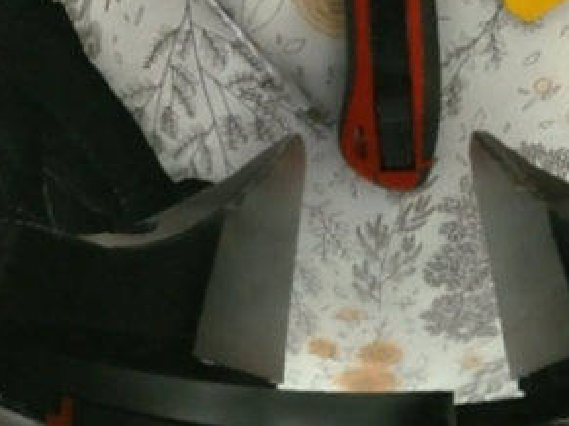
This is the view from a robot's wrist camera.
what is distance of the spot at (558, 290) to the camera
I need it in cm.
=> 7.0 centimetres
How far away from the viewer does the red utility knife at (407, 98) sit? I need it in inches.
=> 6.8 inches
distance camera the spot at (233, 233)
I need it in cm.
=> 9.1 centimetres
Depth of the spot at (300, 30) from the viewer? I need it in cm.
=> 17.4 centimetres
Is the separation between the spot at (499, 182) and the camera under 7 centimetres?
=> No
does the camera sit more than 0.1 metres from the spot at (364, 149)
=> Yes
